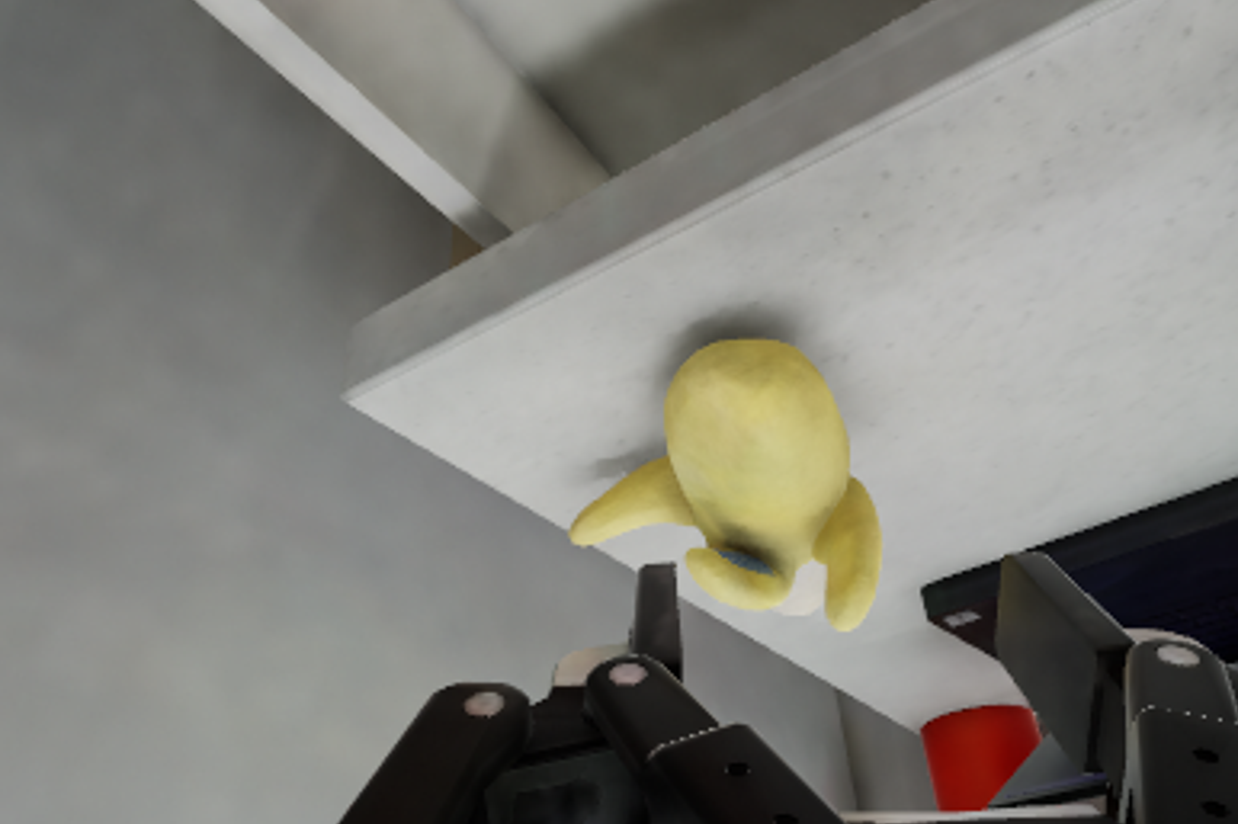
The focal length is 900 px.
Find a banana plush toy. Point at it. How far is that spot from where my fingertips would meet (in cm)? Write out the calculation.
Where the fingertips would meet: pixel (833, 596), depth ≈ 17.1 cm
Banana plush toy: pixel (764, 469), depth ≈ 24.3 cm
Ahead = object depth − fingertip depth = 24.3 − 17.1 = 7.2 cm
Right of the fingertips ≈ -0.6 cm
Down from the fingertips ≈ -2.4 cm
Total distance = √(ahead² + right² + down²) = √(7.2² + (-0.6)² + (-2.4)²) = 7.6 cm
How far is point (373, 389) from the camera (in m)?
0.277
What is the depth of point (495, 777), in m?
0.106
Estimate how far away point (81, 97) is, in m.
0.325
